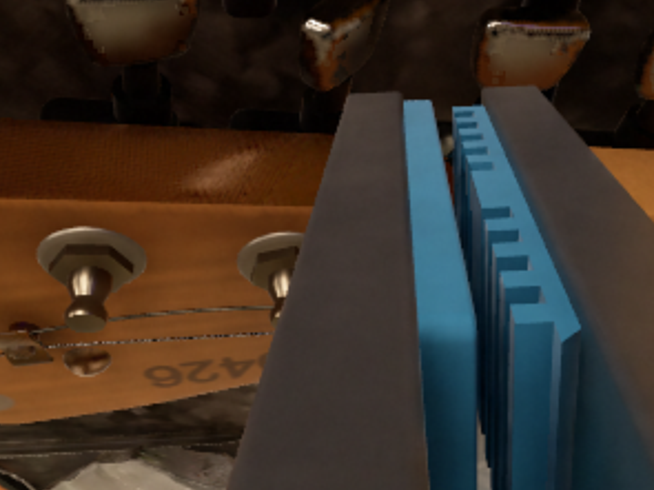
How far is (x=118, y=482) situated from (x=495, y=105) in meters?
0.246

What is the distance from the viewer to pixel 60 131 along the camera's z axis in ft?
0.343

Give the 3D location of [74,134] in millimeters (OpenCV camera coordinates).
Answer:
(-33, -14, 105)

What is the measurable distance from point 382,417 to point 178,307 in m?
0.093

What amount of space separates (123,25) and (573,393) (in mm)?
76

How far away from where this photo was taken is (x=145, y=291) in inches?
4.56

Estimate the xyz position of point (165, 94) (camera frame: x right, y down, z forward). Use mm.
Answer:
(-22, -21, 109)

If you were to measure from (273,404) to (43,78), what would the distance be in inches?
4.79

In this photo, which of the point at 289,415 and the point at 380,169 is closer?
the point at 289,415

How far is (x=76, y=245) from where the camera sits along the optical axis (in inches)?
4.06

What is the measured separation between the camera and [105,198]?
0.099 metres

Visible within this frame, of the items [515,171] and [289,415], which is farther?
[515,171]

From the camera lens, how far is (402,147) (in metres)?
0.063

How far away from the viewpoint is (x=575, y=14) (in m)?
0.103

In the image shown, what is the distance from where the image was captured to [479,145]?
66 millimetres

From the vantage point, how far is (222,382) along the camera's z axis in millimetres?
143

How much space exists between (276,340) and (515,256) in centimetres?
1.7

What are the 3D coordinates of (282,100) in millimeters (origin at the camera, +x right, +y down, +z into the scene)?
(-8, -26, 142)

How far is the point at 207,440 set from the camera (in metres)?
0.268
